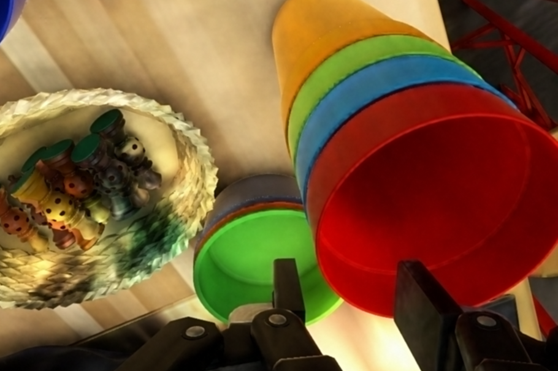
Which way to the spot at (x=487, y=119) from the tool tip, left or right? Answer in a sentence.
With respect to the fingers, the spot at (x=487, y=119) is located on the right.
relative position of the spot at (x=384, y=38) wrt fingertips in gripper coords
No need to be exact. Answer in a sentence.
The TCP reaches the spot at (x=384, y=38) after a tool-frame translation of 1 in right, 3 in up and 3 in forward.
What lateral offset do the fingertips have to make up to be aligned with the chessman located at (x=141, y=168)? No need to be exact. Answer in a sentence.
Measured sideways from the fingers, the position of the chessman located at (x=141, y=168) is 5 in left.
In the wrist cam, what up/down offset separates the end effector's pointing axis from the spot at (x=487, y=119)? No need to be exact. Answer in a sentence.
In the eye-in-hand camera, the up/down gap between the gripper's aim and the spot at (x=487, y=119) is 2 in up.
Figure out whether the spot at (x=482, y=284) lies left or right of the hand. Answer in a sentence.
To line up with the spot at (x=482, y=284), the gripper must shift right.
